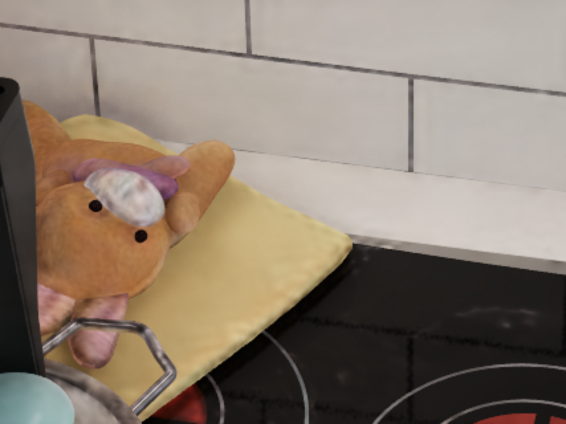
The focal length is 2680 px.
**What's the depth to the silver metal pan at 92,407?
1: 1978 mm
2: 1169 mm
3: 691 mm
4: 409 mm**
3

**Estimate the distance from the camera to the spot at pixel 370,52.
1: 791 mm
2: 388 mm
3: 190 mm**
1

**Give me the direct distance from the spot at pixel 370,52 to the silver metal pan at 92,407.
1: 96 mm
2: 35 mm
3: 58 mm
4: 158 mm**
4

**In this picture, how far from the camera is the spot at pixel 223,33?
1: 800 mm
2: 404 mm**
1

